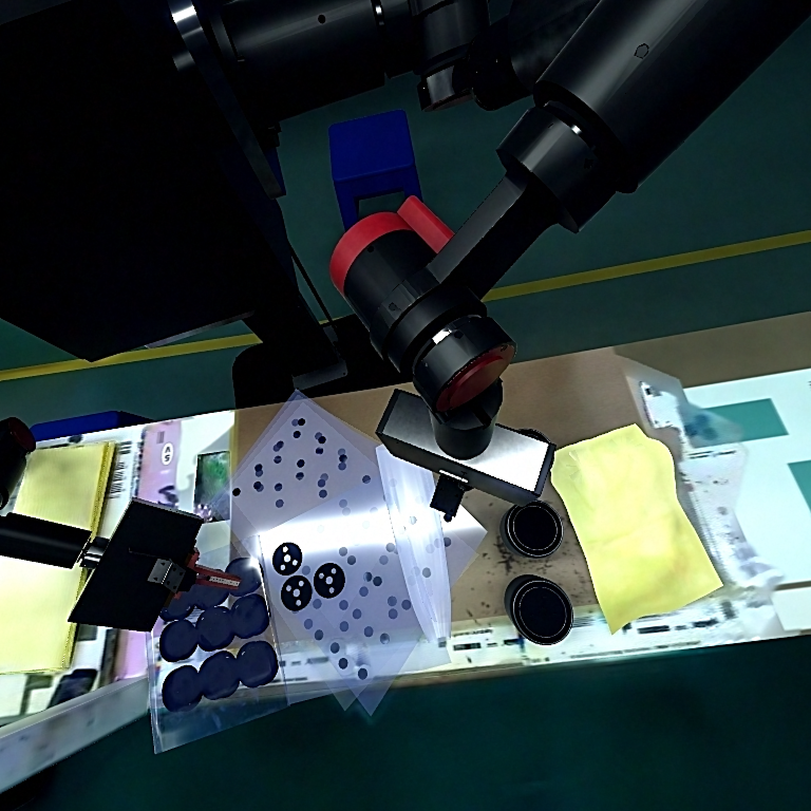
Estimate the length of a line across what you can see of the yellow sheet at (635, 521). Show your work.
True size ≈ 14.7 cm
Opposite edges: (580, 544), (679, 504)
Apparent size = √((679 - 580)² + (544 - 504)²) = 107 px
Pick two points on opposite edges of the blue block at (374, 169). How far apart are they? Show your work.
True size ≈ 27.3 cm
Opposite edges: (332, 179), (414, 161)
Apparent size = √((414 - 332)² + (179 - 161)²) = 84 px
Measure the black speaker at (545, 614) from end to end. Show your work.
True size ≈ 9.3 cm
Opposite edges: (511, 580), (566, 636)
Apparent size = √((566 - 511)² + (636 - 580)²) = 78 px
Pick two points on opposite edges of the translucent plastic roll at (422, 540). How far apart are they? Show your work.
True size ≈ 6.6 cm
Opposite edges: (396, 546), (443, 537)
Apparent size = √((443 - 396)² + (546 - 537)²) = 48 px
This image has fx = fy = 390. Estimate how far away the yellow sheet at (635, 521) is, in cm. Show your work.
Depth = focal length · true size / apparent size = 390 · 14.7 / 107 = 53.6 cm
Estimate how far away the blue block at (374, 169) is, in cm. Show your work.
Depth = focal length · true size / apparent size = 390 · 27.3 / 84 = 126.8 cm
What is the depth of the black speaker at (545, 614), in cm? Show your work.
Depth = focal length · true size / apparent size = 390 · 9.3 / 78 = 46.5 cm
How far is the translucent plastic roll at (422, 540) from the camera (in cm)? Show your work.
Depth = focal length · true size / apparent size = 390 · 6.6 / 48 = 53.6 cm
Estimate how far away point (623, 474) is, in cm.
56.0
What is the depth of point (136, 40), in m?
0.253
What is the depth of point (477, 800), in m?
0.463
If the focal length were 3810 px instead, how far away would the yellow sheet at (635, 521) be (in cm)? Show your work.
Depth = focal length · true size / apparent size = 3810 · 14.7 / 107 = 523.4 cm
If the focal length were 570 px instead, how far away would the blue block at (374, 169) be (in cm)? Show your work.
Depth = focal length · true size / apparent size = 570 · 27.3 / 84 = 185.2 cm
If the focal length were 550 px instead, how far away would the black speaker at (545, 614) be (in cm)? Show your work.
Depth = focal length · true size / apparent size = 550 · 9.3 / 78 = 65.6 cm
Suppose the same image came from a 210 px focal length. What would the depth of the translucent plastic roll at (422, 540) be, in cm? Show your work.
Depth = focal length · true size / apparent size = 210 · 6.6 / 48 = 28.9 cm
